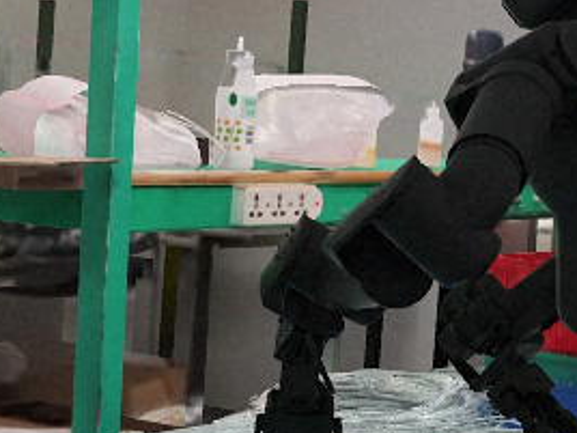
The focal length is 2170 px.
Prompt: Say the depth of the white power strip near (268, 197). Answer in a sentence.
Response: The white power strip near (268, 197) is at a depth of 2.78 m.

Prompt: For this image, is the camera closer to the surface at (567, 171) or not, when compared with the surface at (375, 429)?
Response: Yes.

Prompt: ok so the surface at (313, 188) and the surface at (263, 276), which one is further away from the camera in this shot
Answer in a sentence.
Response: Of the surface at (313, 188) and the surface at (263, 276), the more distant from the viewpoint is the surface at (313, 188).

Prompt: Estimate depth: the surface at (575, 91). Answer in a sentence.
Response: Looking through the camera, the surface at (575, 91) is about 2.33 m away.

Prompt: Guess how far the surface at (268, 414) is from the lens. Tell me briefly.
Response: The scene depth at the surface at (268, 414) is 2.44 m.

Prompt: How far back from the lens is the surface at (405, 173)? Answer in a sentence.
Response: In camera coordinates, the surface at (405, 173) has a depth of 2.11 m.

